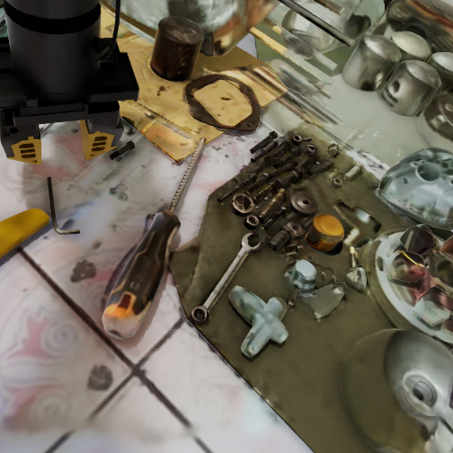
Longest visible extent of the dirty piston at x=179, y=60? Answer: 7.2 cm
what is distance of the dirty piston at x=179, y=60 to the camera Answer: 51.0 cm
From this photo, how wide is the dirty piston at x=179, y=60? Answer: 5.1 cm
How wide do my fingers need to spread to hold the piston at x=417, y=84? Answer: 5.5 cm
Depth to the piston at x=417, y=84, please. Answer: 56.3 cm
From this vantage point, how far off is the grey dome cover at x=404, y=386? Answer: 30.9 cm
